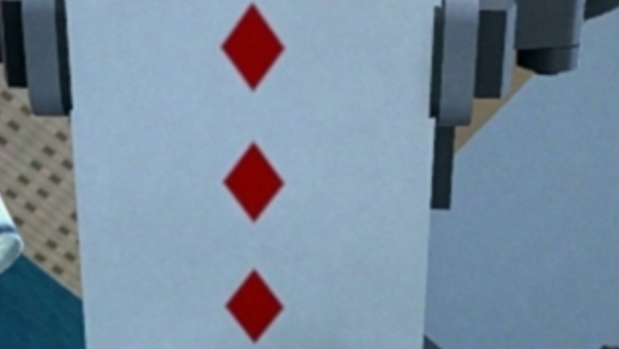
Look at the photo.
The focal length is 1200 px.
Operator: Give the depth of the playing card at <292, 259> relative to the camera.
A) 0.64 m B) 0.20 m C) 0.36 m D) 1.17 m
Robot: B)
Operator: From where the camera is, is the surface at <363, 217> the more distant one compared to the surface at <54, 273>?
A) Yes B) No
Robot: B)
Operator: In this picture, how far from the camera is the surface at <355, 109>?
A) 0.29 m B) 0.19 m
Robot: B)
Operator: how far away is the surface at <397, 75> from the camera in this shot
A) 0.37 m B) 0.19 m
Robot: B)
